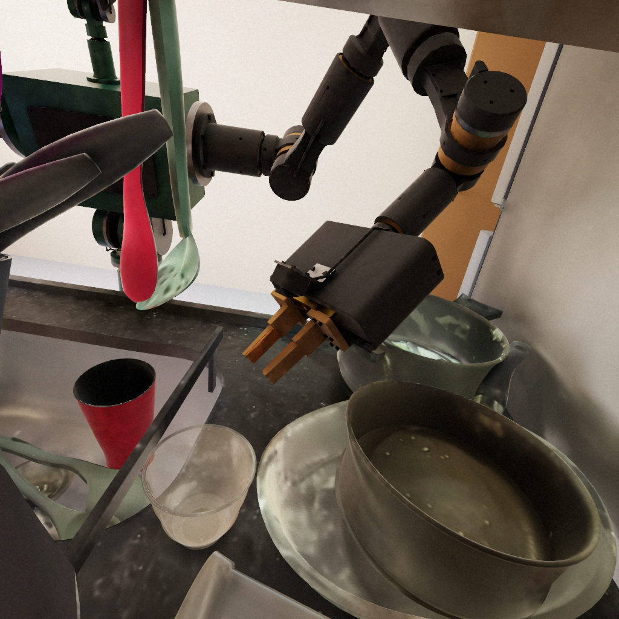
viewer distance to the red spoon at pixel column 139, row 282: 27.1 centimeters
line length the dark saucepan at pixel column 464, row 493 to the small translucent container at pixel column 207, row 488: 21.7 centimeters
depth to the dark saucepan at pixel column 464, row 493: 30.0 centimeters
depth reading for the surface at column 360, row 350: 34.8 centimeters
front-most of the small translucent container at pixel column 207, row 488, the surface at column 434, row 537: The surface at column 434, row 537
the surface at column 509, row 451 camera depth: 32.8 centimeters
camera-to-green slotted spoon at pixel column 164, row 17 distance: 20.6 centimeters
measured distance the green slotted spoon at pixel column 164, row 17 to the surface at column 595, row 513: 41.3 centimeters
